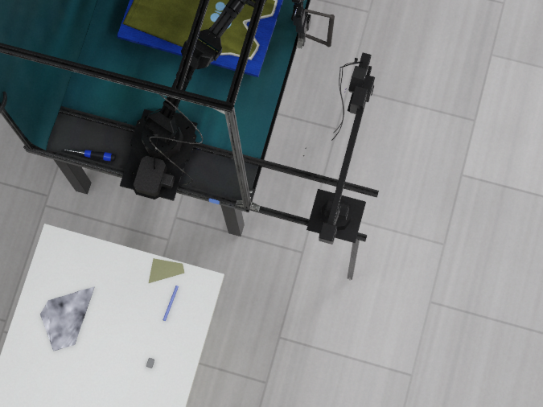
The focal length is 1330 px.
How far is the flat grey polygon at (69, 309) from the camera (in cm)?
427.5
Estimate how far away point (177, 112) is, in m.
4.43
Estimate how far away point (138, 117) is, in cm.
443.1
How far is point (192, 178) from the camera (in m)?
4.36
